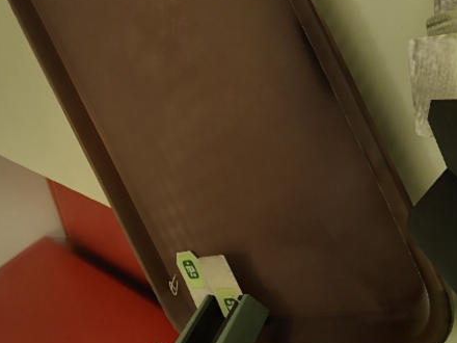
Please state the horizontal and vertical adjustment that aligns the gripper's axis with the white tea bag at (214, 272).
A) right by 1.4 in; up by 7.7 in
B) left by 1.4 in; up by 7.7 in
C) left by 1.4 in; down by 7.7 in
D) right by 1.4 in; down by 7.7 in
D)

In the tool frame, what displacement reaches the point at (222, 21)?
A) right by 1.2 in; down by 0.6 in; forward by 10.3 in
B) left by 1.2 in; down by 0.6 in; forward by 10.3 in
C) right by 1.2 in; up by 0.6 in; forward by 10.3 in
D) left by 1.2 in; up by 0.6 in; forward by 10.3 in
A)

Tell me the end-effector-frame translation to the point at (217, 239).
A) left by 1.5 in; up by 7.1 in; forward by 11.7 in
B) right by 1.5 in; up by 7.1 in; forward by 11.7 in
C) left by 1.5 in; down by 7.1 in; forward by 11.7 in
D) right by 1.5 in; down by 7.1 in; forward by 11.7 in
D)

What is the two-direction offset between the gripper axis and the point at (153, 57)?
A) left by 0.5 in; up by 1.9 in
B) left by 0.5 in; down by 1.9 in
B)

